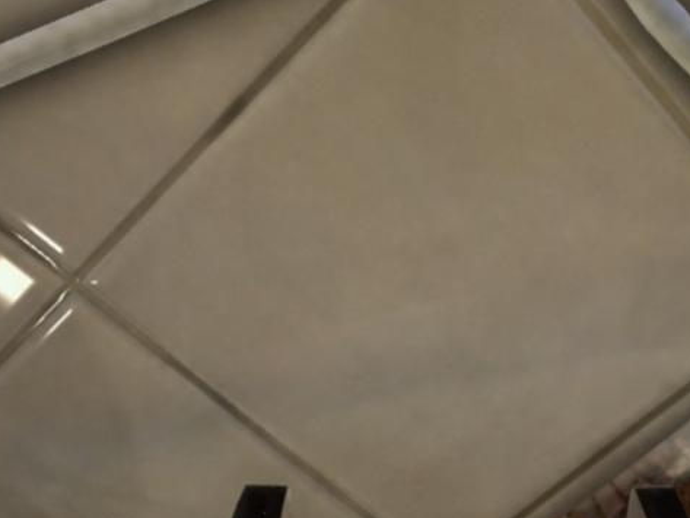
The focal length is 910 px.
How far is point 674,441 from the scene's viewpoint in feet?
0.632

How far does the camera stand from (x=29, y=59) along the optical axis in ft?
0.554

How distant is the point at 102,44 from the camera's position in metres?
0.169

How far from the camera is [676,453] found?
18.9 cm

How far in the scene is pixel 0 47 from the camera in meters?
0.170
